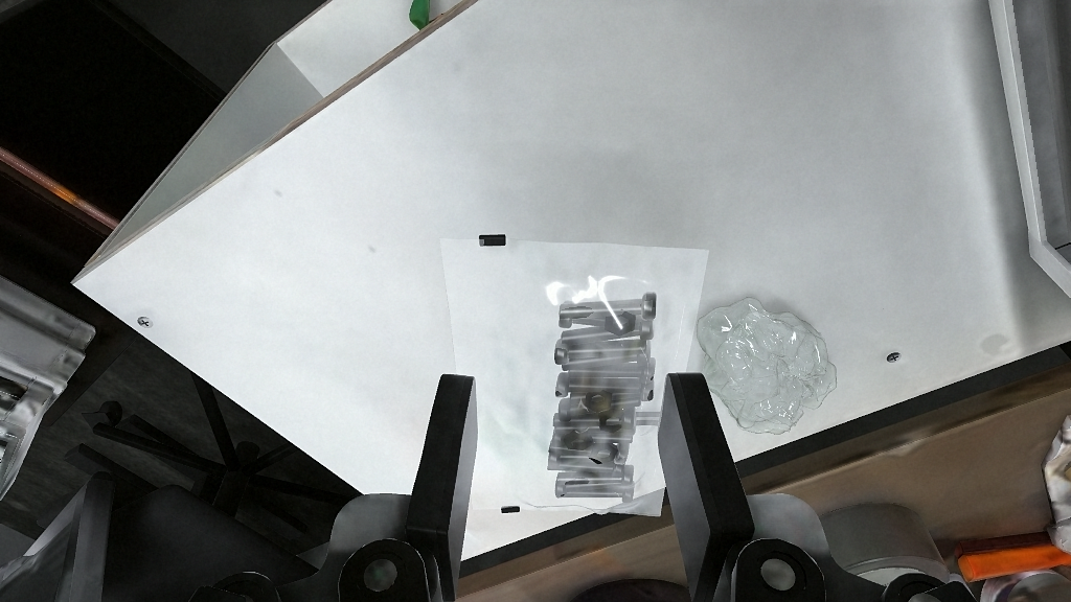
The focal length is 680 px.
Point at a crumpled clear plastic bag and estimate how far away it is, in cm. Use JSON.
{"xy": [752, 350], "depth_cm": 31.5}
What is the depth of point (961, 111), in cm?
26.2
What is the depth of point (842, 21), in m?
0.24
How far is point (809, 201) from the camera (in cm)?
28.7
